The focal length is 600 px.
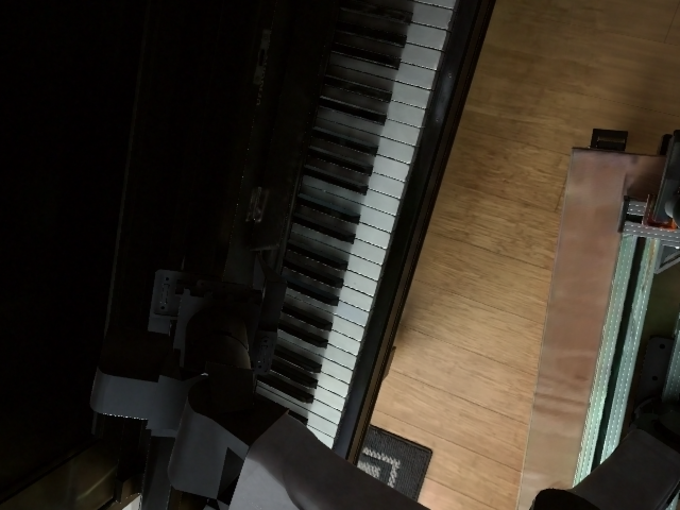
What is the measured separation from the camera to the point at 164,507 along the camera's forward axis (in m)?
0.72

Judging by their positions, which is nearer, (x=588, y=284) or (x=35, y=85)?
(x=35, y=85)

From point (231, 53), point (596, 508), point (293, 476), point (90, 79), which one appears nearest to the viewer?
point (293, 476)

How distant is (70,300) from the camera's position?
74.3 cm

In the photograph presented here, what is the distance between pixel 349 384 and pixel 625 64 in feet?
3.17

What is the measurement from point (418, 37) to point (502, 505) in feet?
4.46

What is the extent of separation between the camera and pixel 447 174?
1512 millimetres

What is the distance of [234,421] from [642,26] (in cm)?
129.0

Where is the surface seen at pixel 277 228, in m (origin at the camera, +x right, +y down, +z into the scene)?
(-0.078, -0.033, 0.752)

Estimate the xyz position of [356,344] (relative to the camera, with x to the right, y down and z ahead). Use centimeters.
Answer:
(2.3, 12.8, 85.6)

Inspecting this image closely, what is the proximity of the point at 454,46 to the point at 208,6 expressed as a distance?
1.046ft

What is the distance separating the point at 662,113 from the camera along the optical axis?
130.8cm

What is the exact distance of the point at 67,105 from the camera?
639 millimetres

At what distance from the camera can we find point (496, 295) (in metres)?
1.53

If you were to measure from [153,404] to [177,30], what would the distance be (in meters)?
0.49

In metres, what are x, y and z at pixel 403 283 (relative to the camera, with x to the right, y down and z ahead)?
(0.090, 0.040, 0.856)

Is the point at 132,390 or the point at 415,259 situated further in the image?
the point at 415,259

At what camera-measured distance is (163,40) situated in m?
0.72

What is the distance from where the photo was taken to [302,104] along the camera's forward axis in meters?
0.70

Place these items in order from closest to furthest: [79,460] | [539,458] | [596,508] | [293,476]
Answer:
[293,476]
[596,508]
[539,458]
[79,460]

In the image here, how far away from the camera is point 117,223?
77.4 cm

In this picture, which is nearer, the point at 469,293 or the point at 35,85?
the point at 35,85

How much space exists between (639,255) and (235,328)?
0.45 metres
